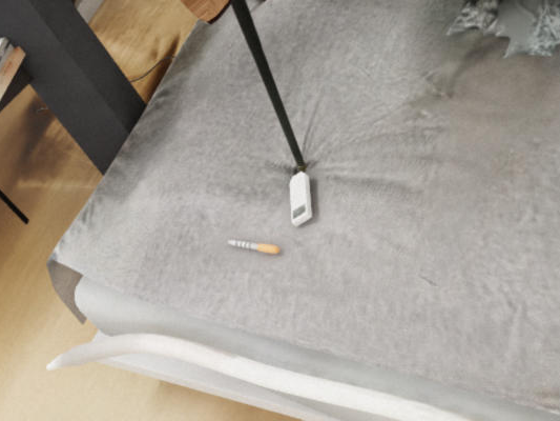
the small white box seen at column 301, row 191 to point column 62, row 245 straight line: 0.63 m
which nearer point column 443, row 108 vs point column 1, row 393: point column 443, row 108
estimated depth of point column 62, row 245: 3.36 m
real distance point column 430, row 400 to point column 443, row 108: 0.62 m
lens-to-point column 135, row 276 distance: 3.16 m
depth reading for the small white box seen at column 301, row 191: 3.06 m
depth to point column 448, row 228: 2.81 m
